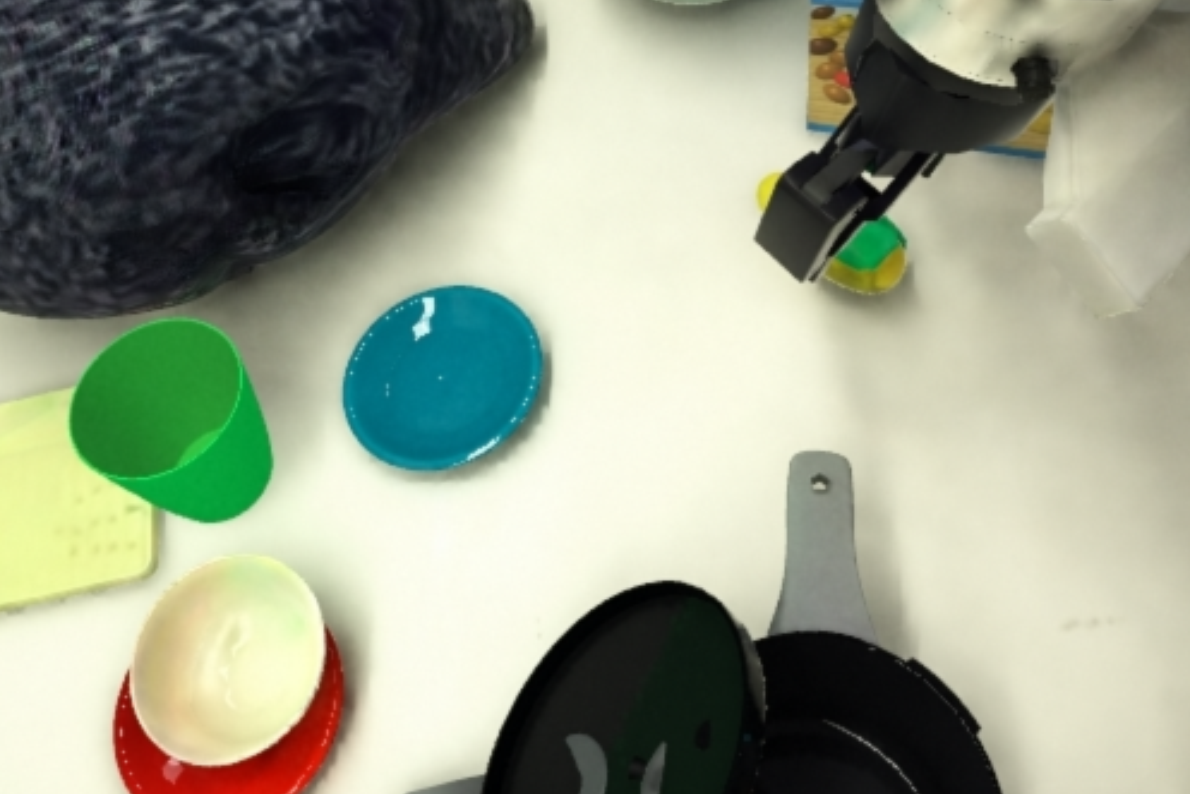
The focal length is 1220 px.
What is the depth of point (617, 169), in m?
0.651
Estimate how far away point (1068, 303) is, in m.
0.561
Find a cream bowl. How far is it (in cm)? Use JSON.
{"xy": [219, 689], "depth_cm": 51.2}
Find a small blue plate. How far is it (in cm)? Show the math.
Pixel: (442, 416)
Edges: (369, 450), (515, 304)
Span in the image = sqrt((515 - 369)**2 + (450 - 304)**2) = 206 px
Physical span ~ 9.8 cm
Depth = focal length * physical span / span in the image = 1220 * 9.8 / 206 = 58.0 cm
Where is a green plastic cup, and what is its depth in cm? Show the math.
Pixel: (207, 437)
Edges: (91, 364), (273, 465)
Span in the image = sqrt((273 - 91)**2 + (465 - 364)**2) = 208 px
Physical span ~ 9.3 cm
Depth = focal length * physical span / span in the image = 1220 * 9.3 / 208 = 54.5 cm
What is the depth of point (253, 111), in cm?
53.7
